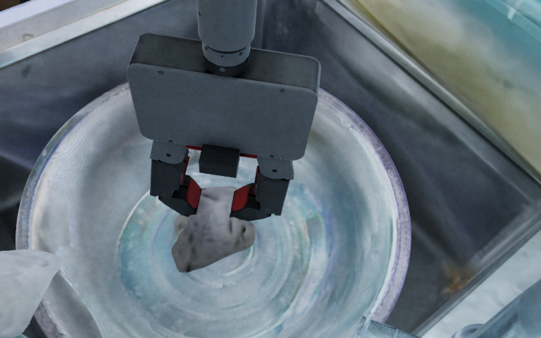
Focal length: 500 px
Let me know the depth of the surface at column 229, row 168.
About 524 mm
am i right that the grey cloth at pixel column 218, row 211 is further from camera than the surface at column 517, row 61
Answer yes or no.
Yes
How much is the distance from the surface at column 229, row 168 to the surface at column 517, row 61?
About 305 mm
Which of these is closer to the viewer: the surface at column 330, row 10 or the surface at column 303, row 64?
The surface at column 303, row 64
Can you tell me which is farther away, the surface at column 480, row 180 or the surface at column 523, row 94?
The surface at column 480, row 180
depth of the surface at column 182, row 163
About 602 mm
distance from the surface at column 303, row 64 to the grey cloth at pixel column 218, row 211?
About 279 mm
